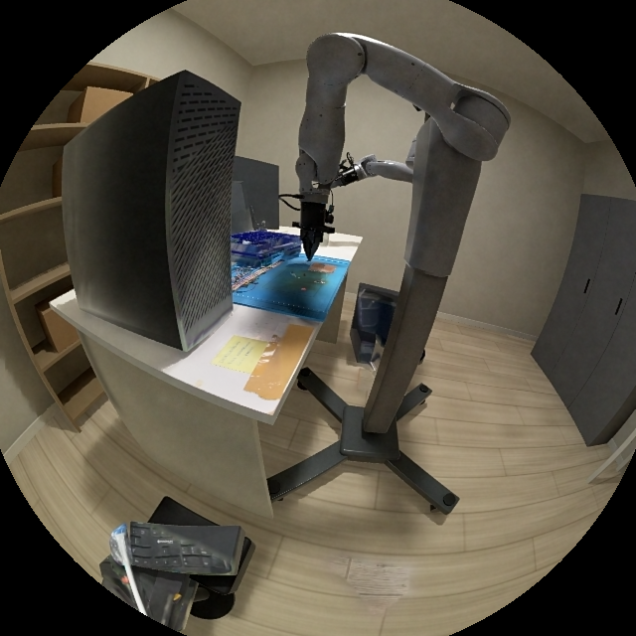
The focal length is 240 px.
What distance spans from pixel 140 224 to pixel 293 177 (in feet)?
7.74

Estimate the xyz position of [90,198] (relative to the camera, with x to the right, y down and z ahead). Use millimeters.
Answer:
(-350, -184, 210)

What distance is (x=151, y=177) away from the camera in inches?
7.30

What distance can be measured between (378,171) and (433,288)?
0.62 metres

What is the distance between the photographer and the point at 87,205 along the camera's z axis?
21.6cm

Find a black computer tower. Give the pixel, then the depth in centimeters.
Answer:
(143,238), 22.1 centimeters

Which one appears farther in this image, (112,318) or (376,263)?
(376,263)

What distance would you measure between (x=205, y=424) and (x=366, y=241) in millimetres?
2255

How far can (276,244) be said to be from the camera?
2.382ft

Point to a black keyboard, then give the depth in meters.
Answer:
(203, 555), 0.195 meters

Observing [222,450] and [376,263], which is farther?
[376,263]

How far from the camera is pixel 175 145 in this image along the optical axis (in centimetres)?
17.0

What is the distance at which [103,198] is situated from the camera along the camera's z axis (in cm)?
20.6

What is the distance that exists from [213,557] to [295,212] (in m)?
2.58

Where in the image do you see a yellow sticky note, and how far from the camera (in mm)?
(241,355), 308 mm

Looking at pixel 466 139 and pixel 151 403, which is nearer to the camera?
pixel 466 139

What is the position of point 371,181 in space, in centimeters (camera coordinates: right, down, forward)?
(51.7, -132.9, 200.3)

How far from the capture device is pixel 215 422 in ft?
1.23

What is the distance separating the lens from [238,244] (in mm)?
605

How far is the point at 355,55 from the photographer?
0.675ft
